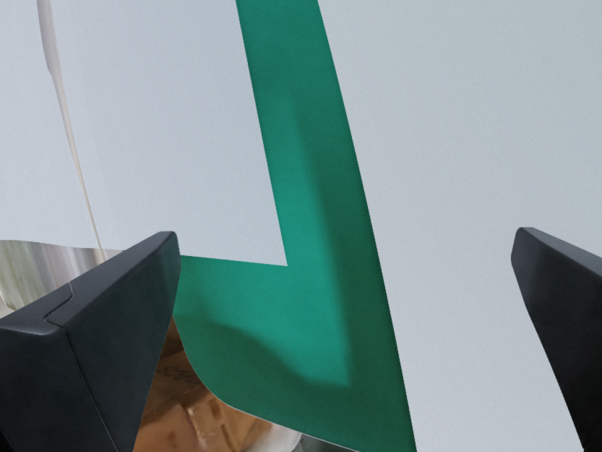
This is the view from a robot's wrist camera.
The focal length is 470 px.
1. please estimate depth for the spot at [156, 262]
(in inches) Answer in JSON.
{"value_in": 3.8}
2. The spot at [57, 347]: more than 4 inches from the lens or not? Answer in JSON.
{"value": false}
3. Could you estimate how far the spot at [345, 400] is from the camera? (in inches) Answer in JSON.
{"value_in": 7.1}
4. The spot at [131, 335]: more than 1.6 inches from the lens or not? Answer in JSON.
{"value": true}
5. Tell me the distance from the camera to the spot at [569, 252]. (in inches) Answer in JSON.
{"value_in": 3.6}
